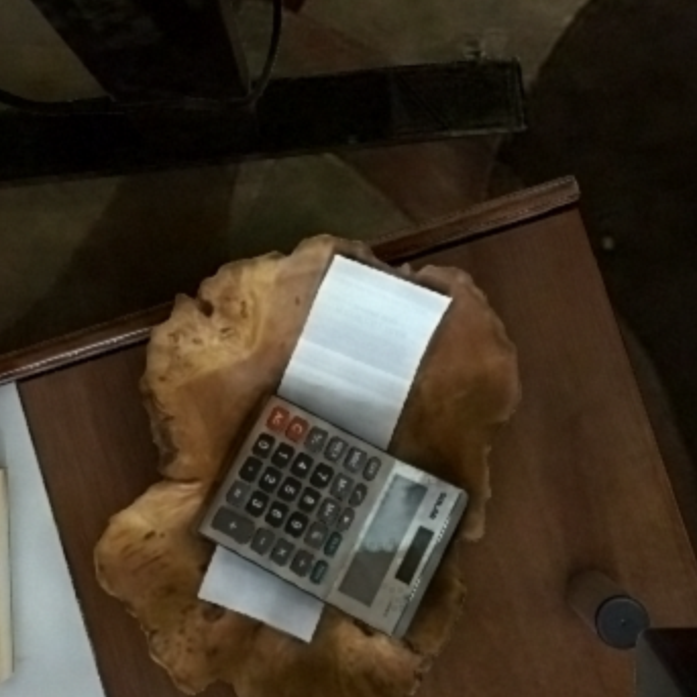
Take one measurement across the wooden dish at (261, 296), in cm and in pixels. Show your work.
Actual span ~ 20.8 cm
Opposite edges: (157, 448), (480, 537)
Apparent span = sqrt((480 - 157)**2 + (537 - 448)**2) = 335 px
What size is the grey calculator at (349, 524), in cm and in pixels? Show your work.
Actual span ~ 14.2 cm
Opposite edges: (232, 463), (435, 568)
Apparent span = sqrt((435 - 232)**2 + (568 - 463)**2) = 229 px
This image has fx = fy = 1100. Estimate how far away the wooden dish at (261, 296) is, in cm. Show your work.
Distance from the camera = focal length * actual span / apparent span = 1100 * 20.8 / 335 = 68.3 cm
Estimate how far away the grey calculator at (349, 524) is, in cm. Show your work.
Distance from the camera = focal length * actual span / apparent span = 1100 * 14.2 / 229 = 68.2 cm
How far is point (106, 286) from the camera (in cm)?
115.6
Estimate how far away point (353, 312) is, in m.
0.709
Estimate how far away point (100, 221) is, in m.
1.161
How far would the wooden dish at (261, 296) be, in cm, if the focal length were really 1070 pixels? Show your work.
Distance from the camera = focal length * actual span / apparent span = 1070 * 20.8 / 335 = 66.4 cm
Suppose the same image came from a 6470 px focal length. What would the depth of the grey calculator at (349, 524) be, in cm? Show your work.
Distance from the camera = focal length * actual span / apparent span = 6470 * 14.2 / 229 = 401.2 cm
